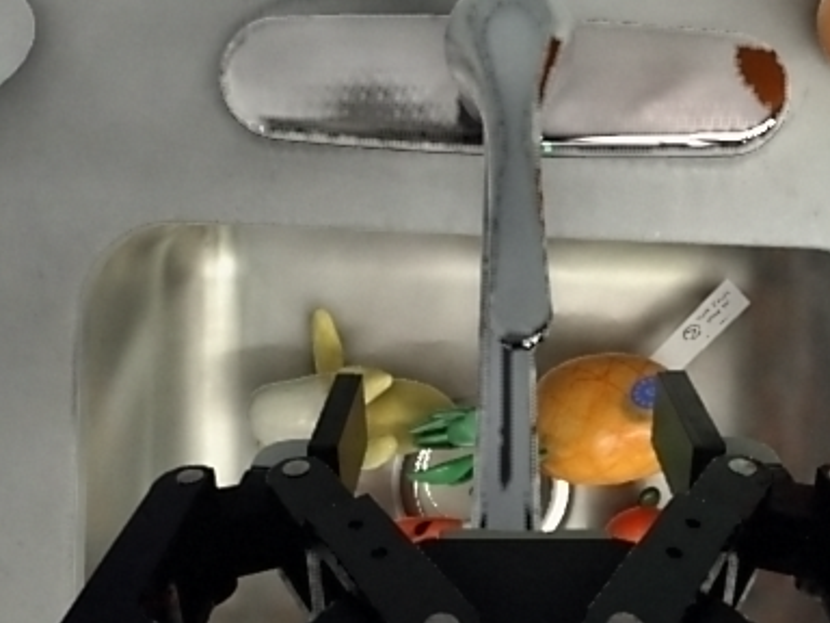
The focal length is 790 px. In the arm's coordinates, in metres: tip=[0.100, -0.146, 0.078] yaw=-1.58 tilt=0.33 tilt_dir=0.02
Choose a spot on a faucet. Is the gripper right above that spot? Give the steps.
Faucet: at (511, 33)
Going straight down, the gripper lands at: (507, 379)
Offset right in the image ≈ 0.001 m
Offset up in the image ≈ 0.106 m
Image right, in the arm's axes = (cos(yaw), sin(yaw)) = (cos(-1.58), sin(-1.58)) = (-0.009, -1.000)
Image up, in the arm's axes = (-sin(yaw), cos(yaw)) = (1.000, -0.009)
Move = offset right × image right + offset up × image up = 0.001 × (-0.009, -1.000) + 0.106 × (1.000, -0.009) = (0.106, -0.002) m
Target = tip + move = (0.100, -0.146) + (0.106, -0.002) = (0.206, -0.148) m
Length of the move = √(0.106² + (-0.002)²) = 0.106 m
Lined up (within 0.02 m)? 0.106 ≥ 0.02, so no
